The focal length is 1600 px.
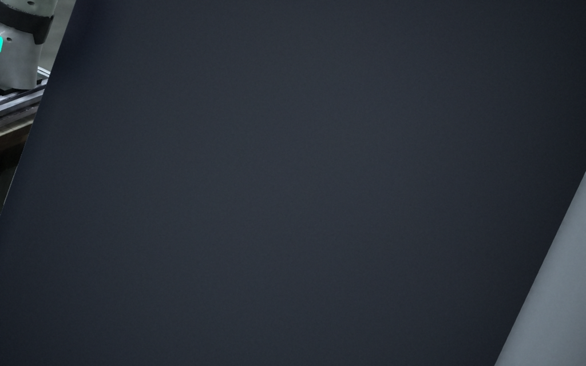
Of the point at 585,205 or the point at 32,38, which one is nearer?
the point at 585,205

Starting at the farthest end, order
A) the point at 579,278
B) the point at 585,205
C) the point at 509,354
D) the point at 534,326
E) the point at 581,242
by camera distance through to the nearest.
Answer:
1. the point at 509,354
2. the point at 585,205
3. the point at 534,326
4. the point at 581,242
5. the point at 579,278

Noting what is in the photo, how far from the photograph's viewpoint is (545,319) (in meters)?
1.213

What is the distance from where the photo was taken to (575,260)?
117.4 centimetres

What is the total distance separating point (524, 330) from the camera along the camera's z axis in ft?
5.006

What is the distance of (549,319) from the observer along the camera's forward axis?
1.162 meters

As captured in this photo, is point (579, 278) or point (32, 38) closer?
point (579, 278)

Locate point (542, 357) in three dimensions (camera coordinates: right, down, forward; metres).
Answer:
(0.159, 0.111, 1.018)

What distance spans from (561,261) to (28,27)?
1.670m

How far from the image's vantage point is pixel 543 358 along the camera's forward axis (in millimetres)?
1000

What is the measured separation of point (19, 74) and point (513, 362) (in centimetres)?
165.8

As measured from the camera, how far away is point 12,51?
288.2 cm

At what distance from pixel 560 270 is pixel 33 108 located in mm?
1770

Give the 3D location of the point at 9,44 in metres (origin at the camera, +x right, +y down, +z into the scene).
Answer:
(-0.509, -0.249, 2.874)

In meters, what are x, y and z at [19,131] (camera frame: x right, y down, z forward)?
(-0.491, -0.093, 2.873)

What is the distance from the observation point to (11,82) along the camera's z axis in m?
2.899

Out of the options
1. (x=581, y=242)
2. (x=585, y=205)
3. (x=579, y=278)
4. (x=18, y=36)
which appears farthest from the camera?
(x=18, y=36)

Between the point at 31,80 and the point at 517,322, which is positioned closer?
the point at 517,322

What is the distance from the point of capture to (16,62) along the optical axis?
289.3 centimetres

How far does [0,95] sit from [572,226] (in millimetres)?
1576

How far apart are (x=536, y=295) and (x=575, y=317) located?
2.504 feet

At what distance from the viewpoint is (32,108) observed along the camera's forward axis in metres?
2.955

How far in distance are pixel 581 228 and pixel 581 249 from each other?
0.167 m
